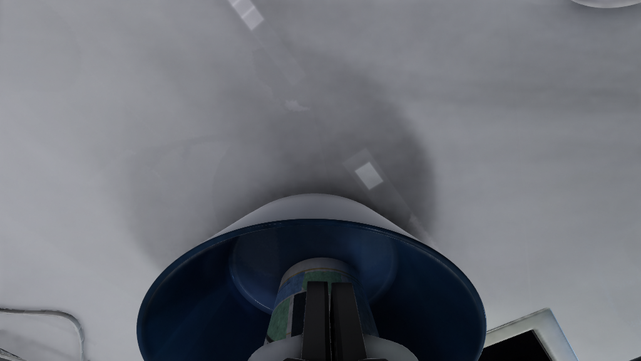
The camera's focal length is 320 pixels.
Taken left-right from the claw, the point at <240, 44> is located 41 mm to the left.
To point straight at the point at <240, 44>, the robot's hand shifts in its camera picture up.
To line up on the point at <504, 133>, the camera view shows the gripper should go up.
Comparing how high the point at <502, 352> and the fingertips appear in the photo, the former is lower.
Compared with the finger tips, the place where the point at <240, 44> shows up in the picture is higher.
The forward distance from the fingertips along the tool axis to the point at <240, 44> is 64 mm.
